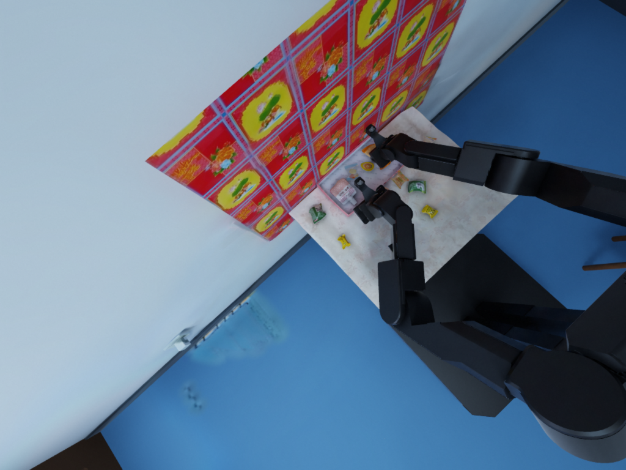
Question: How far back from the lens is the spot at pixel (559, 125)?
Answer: The spot at pixel (559, 125) has a depth from the camera of 63.0 inches.

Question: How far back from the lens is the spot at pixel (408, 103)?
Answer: The spot at pixel (408, 103) has a depth from the camera of 43.5 inches.

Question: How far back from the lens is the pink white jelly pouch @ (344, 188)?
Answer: The pink white jelly pouch @ (344, 188) has a depth from the camera of 40.5 inches.

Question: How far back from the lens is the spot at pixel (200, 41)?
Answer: The spot at pixel (200, 41) has a depth from the camera of 14.5 inches.

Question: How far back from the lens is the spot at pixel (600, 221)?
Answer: The spot at pixel (600, 221) has a depth from the camera of 58.2 inches.

